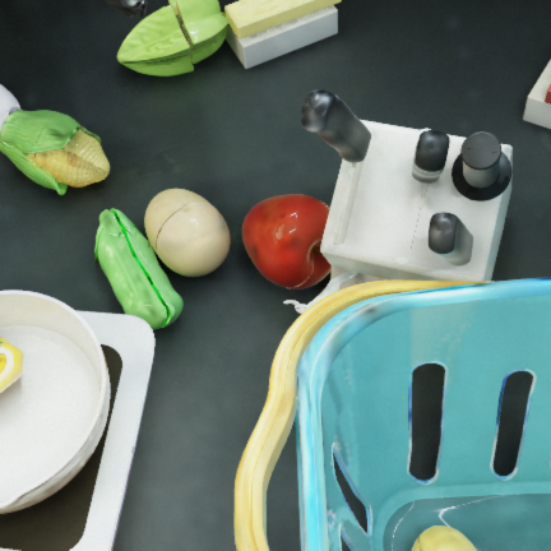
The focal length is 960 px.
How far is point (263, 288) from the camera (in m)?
0.556
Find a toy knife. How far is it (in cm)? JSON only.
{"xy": [343, 132], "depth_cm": 38.8}
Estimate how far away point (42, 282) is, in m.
0.582
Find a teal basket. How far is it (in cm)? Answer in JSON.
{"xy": [327, 383], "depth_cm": 38.0}
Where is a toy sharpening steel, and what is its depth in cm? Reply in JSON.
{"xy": [478, 154], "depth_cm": 36.7}
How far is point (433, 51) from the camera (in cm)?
64.4
